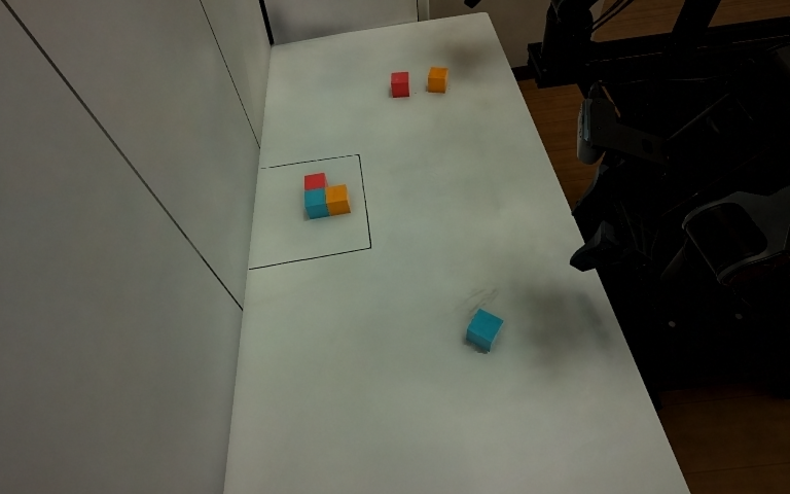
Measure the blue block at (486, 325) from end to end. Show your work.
True size ≈ 5.3 cm
Endpoints: (476, 344), (492, 315)
Apparent size = √((492 − 476)² + (344 − 315)²) = 33 px
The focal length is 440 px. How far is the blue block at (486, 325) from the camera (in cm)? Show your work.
Distance = focal length × true size ÷ apparent size = 440 × 5.3 ÷ 33 = 70.7 cm
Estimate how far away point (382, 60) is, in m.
1.12
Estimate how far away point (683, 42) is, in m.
0.64
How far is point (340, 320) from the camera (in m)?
0.72
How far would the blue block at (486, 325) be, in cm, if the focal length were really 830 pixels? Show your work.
Distance = focal length × true size ÷ apparent size = 830 × 5.3 ÷ 33 = 133.3 cm
